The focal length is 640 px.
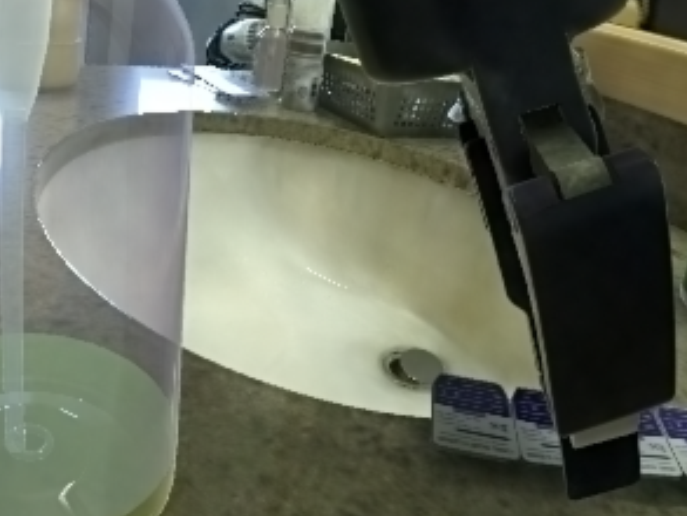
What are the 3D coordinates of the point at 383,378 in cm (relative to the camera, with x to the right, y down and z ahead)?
(3.3, 9.5, 49.7)

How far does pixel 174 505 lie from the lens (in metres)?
0.154

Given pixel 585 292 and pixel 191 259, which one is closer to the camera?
pixel 585 292

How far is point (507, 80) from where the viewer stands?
0.417 ft

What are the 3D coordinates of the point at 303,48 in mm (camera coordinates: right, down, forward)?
(-35, -197, 577)

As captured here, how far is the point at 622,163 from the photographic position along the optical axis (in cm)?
10.3

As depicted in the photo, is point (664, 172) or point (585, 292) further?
point (664, 172)

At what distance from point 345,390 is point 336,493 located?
0.968 feet

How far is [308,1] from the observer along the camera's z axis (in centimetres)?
55.9

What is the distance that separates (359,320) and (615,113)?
28.7cm

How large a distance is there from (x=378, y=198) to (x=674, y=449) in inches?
16.25

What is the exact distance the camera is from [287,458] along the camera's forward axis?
0.181m

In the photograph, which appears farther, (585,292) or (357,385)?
(357,385)

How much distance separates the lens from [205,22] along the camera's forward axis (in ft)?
4.251

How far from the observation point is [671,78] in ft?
1.507

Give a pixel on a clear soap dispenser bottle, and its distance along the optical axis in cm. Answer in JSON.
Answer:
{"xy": [64, 256], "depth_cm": 9.2}

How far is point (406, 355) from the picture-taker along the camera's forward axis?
0.519m

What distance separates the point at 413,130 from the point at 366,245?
0.376 feet
